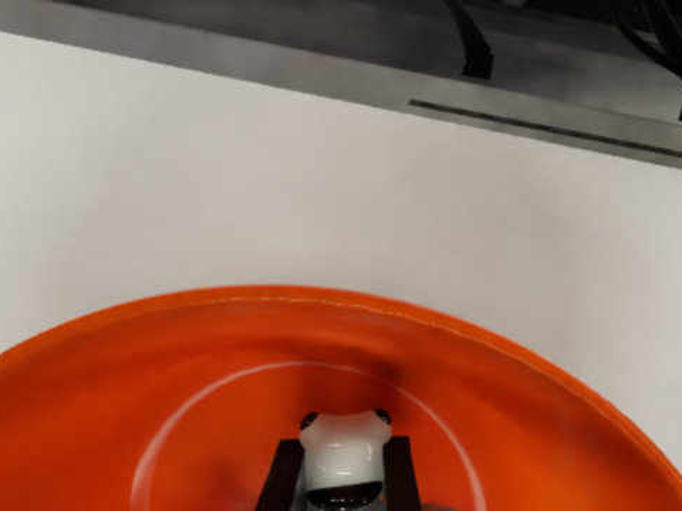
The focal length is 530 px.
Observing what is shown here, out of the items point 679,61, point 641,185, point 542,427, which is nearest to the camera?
point 542,427

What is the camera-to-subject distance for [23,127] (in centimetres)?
15.0

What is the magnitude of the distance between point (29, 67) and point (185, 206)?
0.178ft

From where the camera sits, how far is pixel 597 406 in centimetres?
8.5

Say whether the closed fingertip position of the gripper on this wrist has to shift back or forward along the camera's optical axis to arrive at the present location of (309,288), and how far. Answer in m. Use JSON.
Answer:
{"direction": "back", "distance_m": 0.055}

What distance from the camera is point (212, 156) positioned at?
0.15m

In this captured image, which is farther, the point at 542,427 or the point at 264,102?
the point at 264,102

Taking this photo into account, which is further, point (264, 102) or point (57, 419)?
point (264, 102)

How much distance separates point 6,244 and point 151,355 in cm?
6.8

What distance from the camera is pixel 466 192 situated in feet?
0.48

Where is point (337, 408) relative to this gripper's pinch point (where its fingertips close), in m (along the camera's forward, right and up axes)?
(0.016, -0.002, 0.012)

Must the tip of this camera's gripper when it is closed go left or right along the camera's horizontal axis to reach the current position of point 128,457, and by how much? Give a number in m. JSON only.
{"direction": "left", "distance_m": 0.062}

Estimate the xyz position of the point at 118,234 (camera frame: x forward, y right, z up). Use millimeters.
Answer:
(154, -62, 6)

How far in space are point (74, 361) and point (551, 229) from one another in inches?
4.76

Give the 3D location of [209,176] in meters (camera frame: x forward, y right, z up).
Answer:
(0.150, -0.036, 0.022)

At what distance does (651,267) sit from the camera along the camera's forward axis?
0.15 metres

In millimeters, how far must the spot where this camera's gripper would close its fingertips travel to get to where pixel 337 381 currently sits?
25

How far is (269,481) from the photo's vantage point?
0.12 meters

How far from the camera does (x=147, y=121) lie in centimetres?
14.8

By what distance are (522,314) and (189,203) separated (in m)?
0.10

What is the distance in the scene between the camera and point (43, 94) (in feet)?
0.49

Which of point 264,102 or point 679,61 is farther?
point 679,61

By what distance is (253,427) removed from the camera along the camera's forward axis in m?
0.16

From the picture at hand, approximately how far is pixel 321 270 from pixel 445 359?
2.04 inches

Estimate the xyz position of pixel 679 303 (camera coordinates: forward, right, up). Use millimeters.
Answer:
(149, 98, -14)

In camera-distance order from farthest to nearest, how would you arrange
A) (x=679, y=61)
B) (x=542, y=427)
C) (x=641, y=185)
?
(x=679, y=61)
(x=641, y=185)
(x=542, y=427)

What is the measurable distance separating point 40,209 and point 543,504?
15.8 cm
